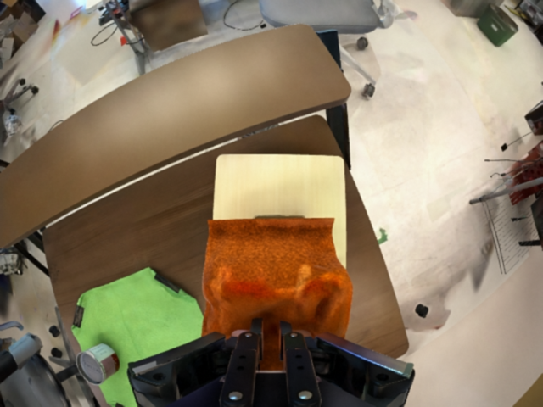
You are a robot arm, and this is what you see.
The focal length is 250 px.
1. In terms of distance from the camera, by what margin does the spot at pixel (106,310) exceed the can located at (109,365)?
50 mm
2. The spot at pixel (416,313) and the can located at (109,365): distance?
1242 mm
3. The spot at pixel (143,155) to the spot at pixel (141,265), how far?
202 mm
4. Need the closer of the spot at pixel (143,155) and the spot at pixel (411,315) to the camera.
the spot at pixel (143,155)
